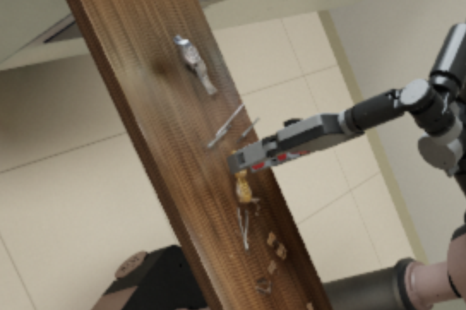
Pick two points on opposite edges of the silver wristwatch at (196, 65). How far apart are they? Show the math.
Real size ~ 13.4 cm
Edges: (177, 36), (215, 92)
Size in the image = sqrt((215 - 177)**2 + (92 - 36)**2) = 68 px
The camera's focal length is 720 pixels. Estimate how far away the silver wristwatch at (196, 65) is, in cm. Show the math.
Depth = focal length * real size / size in the image = 720 * 13.4 / 68 = 141.9 cm
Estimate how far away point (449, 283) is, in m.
1.78
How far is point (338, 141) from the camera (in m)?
1.39
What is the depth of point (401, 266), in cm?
186.6
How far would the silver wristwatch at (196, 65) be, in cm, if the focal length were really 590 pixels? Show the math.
Depth = focal length * real size / size in the image = 590 * 13.4 / 68 = 116.3 cm
